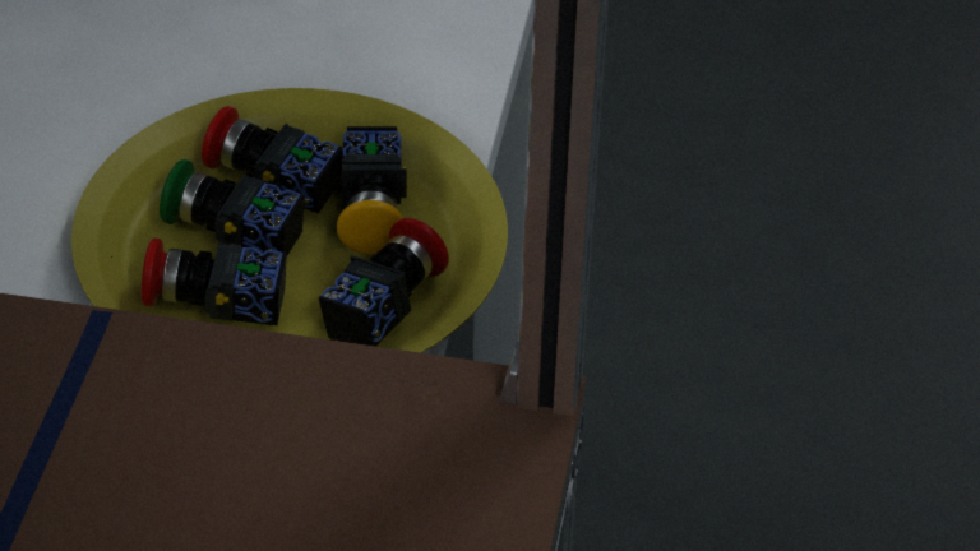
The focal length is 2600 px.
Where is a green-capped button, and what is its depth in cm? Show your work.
Pixel: (202, 194)
Endpoints: (163, 185), (302, 231)
Apparent span = √((302 − 163)² + (231 − 185)²) = 146 px
Actual span ≈ 8.5 cm
Depth = focal length × actual span / apparent span = 2600 × 8.5 / 146 = 151.4 cm
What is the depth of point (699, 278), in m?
2.49
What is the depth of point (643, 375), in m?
2.40
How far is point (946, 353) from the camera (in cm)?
242.9
